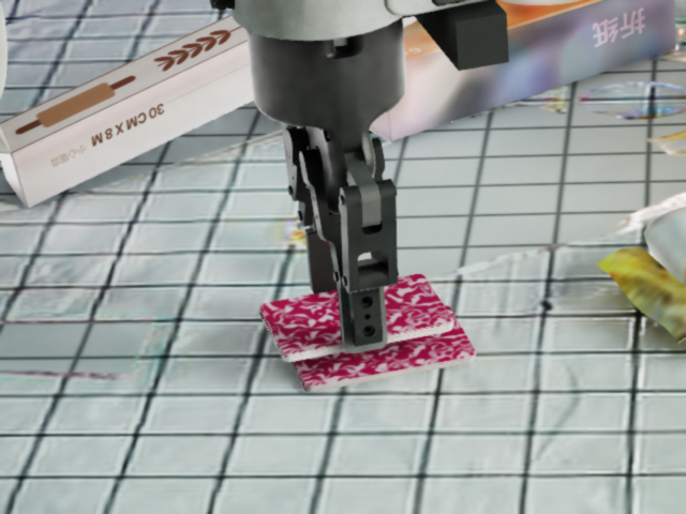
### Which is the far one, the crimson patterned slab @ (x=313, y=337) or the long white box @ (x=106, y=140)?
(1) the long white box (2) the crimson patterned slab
1

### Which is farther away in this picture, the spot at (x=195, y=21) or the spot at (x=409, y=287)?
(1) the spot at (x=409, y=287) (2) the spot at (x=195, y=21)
2

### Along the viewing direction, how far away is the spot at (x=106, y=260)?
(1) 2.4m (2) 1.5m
2

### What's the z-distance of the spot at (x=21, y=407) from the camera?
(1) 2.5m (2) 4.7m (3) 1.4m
3

